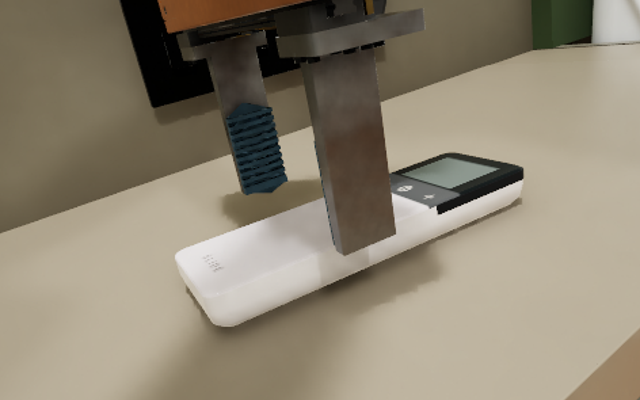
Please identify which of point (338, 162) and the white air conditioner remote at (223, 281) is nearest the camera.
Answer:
Point (338, 162)
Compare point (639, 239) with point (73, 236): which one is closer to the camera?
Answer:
Point (639, 239)
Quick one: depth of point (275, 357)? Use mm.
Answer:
179mm
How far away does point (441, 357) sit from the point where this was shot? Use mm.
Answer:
164mm
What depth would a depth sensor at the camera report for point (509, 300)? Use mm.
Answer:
186mm
